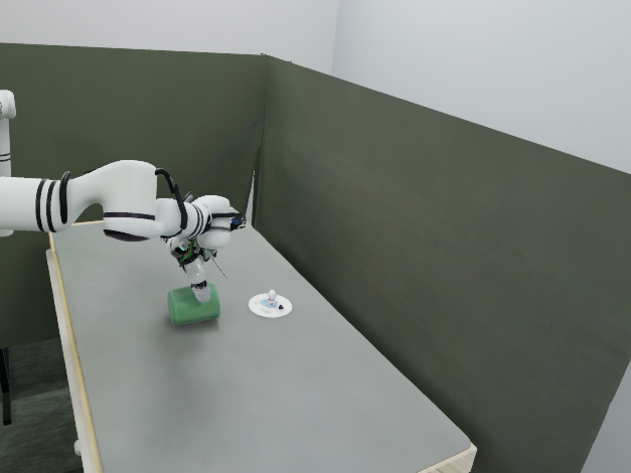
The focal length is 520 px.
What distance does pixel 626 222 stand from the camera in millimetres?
846

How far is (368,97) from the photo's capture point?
1412mm

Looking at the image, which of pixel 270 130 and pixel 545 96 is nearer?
pixel 545 96

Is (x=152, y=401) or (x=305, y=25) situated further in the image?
(x=305, y=25)

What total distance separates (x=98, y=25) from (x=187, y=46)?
15.17 inches

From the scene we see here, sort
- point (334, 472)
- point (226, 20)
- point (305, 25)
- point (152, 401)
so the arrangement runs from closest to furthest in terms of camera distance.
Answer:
point (334, 472)
point (152, 401)
point (226, 20)
point (305, 25)

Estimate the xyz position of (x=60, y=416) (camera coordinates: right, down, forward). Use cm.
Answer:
(-94.0, 66.4, 192.2)

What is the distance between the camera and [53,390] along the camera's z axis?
2.034m

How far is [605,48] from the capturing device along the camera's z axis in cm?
150.2

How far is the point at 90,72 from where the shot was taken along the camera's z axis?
165.6 cm

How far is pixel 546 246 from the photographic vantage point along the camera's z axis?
0.981 m

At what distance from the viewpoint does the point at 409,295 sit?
4.472 feet

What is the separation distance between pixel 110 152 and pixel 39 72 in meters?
0.321

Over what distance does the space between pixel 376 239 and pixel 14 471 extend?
4.579 ft

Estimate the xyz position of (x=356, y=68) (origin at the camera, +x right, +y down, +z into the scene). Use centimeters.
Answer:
(20.4, -82.9, 258.1)

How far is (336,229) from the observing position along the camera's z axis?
64.76 inches

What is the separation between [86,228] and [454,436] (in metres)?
1.206
